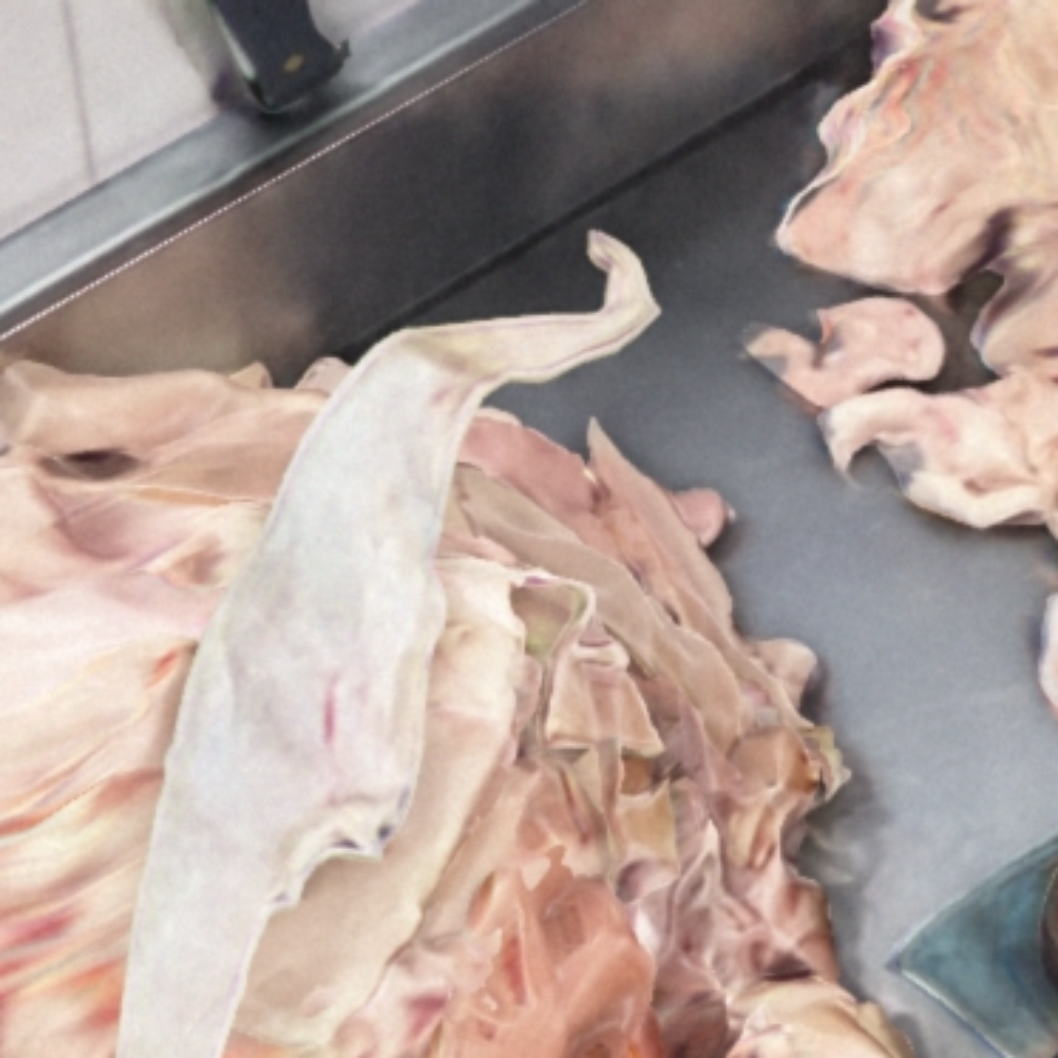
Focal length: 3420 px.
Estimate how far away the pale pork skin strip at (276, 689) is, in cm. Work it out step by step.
True size ~ 7.5 cm
Endpoints: (196, 649), (419, 762)
Size in the image = sqrt((419 - 196)**2 + (762 - 649)**2) = 250 px
Depth = focal length * true size / size in the image = 3420 * 7.5 / 250 = 102.6 cm
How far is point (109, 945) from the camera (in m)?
1.047
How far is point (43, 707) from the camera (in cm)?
106.2
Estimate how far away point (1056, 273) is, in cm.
123.2
